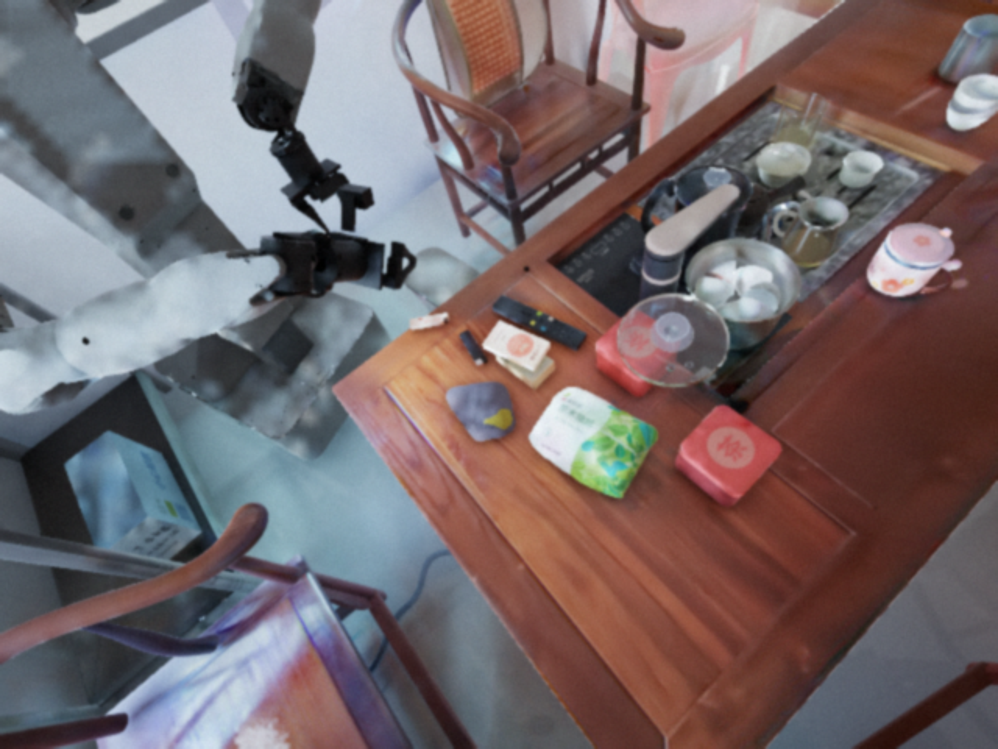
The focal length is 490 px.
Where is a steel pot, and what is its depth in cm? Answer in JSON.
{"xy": [739, 247], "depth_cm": 79.5}
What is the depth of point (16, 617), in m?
1.29
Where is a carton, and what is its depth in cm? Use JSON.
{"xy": [142, 489], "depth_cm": 131.5}
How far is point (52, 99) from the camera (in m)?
0.77
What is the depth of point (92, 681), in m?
1.27
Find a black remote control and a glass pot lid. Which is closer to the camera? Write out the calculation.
Black remote control: pixel (571, 336), depth ~ 82.7 cm
Glass pot lid: pixel (679, 333), depth ~ 69.1 cm
Compare the depths: 69.1 < 82.7
Closer to the camera: glass pot lid
